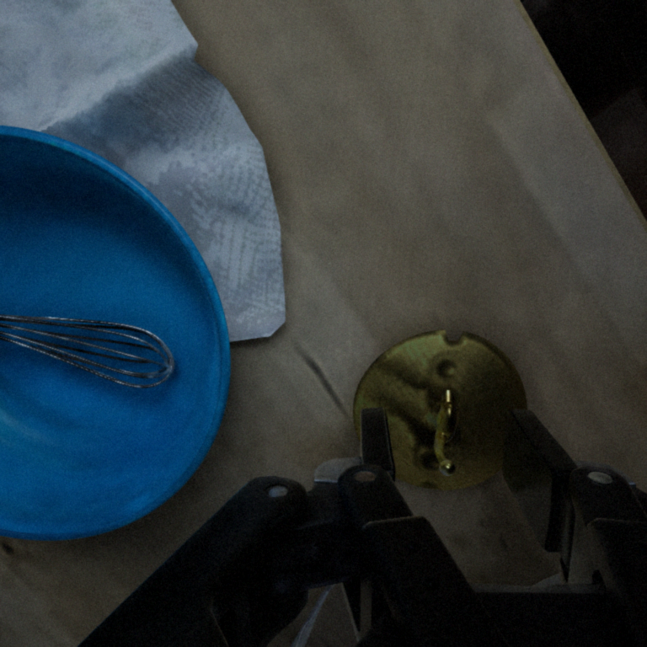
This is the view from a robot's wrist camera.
Estimate the distance from the camera to the small metal whisk near (169, 364). Answer in a sentence.
Answer:
Along the camera's viewing axis, the small metal whisk near (169, 364) is 0.181 m out.
Under 0.3 m from the camera, the surface at (206, 127)?
Answer:
yes
In this picture, how far from the camera is the surface at (183, 130)? Answer in a sentence.
Answer:
The photo places the surface at (183, 130) at a depth of 0.168 m.
How far is the surface at (475, 553) from where the picture was taken? Answer in a sentence.
Answer:
The distance from the camera to the surface at (475, 553) is 0.210 m.
